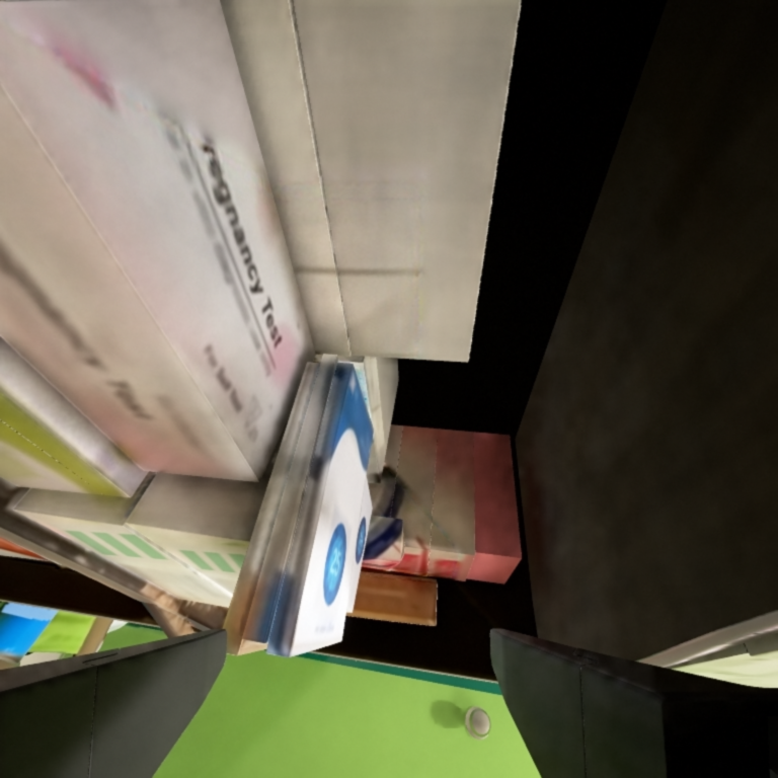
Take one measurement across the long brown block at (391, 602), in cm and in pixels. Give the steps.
True size ~ 4.7 cm
Edges: (390, 620), (395, 575)
Apparent size = sqrt((395 - 390)**2 + (620 - 575)**2) = 45 px
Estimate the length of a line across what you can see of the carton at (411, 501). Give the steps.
True size ~ 16.3 cm
Edges: (407, 573), (417, 426)
Apparent size = sqrt((417 - 407)**2 + (573 - 426)**2) = 147 px
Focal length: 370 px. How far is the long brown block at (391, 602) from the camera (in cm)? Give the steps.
Depth = focal length * true size / apparent size = 370 * 4.7 / 45 = 38.6 cm
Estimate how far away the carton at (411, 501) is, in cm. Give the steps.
Depth = focal length * true size / apparent size = 370 * 16.3 / 147 = 41.0 cm
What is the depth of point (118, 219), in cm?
9.1
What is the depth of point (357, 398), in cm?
21.4
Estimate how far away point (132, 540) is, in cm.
19.4
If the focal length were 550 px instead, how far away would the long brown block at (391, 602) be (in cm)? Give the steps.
Depth = focal length * true size / apparent size = 550 * 4.7 / 45 = 57.4 cm
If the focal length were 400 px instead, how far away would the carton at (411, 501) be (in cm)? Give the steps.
Depth = focal length * true size / apparent size = 400 * 16.3 / 147 = 44.4 cm
